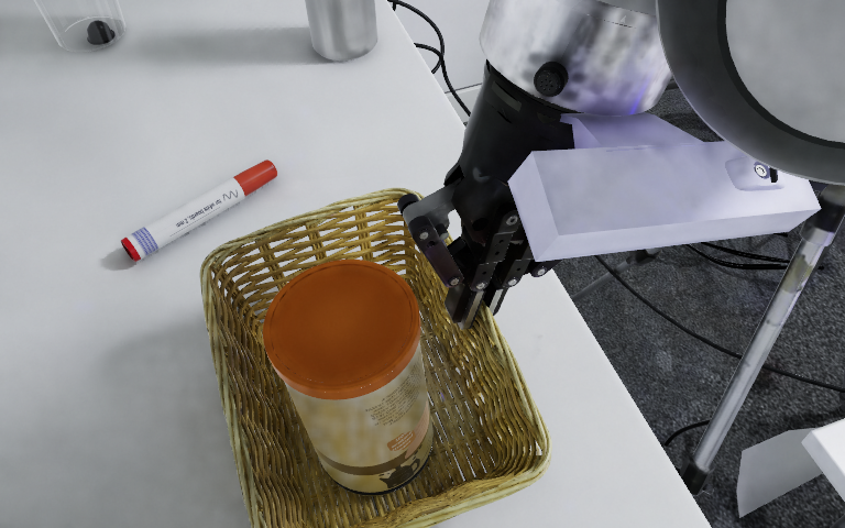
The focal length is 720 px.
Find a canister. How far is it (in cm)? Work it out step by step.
Pixel: (337, 348)
Edges: (271, 365), (414, 293)
Size in pixels = sqrt((414 - 271)**2 + (365 - 293)**2) = 160 px
Actual size ~ 7.6 cm
Depth = focal length * actual size / size in pixels = 720 * 7.6 / 160 = 34.2 cm
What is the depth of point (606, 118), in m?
0.305
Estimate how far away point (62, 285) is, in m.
0.578
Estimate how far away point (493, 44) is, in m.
0.309
